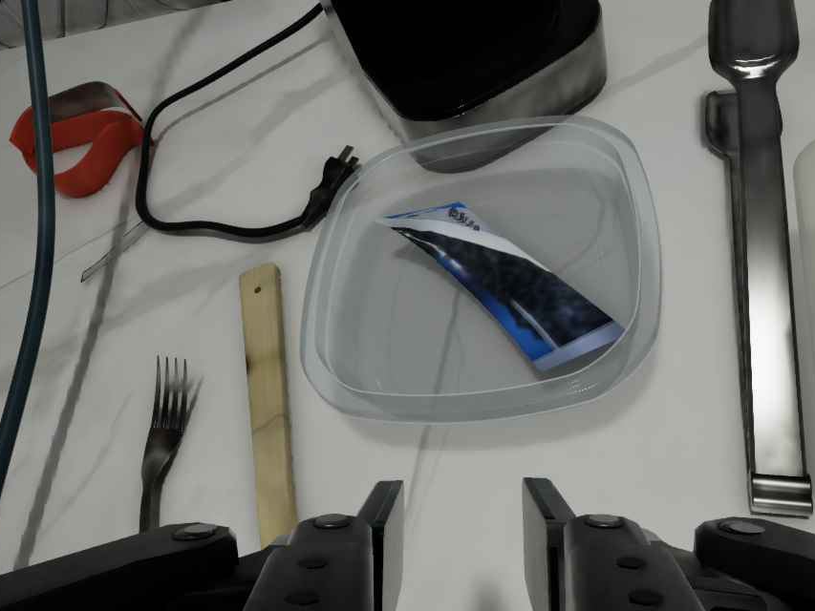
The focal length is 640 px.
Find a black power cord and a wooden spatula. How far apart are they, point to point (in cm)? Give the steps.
Black power cord: pixel (312, 210), depth ≈ 40.4 cm
Wooden spatula: pixel (277, 502), depth ≈ 29.9 cm
Offset across the image ≈ 15.4 cm
Depth offset = 40.4 − 29.9 = 10.5 cm
Total distance = √(offset across the image² + depth offset²) = √(15.4² + 10.5²) = 18.6 cm
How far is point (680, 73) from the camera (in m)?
0.394
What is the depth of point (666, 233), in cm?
33.2
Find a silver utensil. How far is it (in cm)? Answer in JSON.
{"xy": [778, 448], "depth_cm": 24.4}
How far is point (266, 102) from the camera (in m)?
0.511
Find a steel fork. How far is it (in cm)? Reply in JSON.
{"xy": [160, 439], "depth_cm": 34.7}
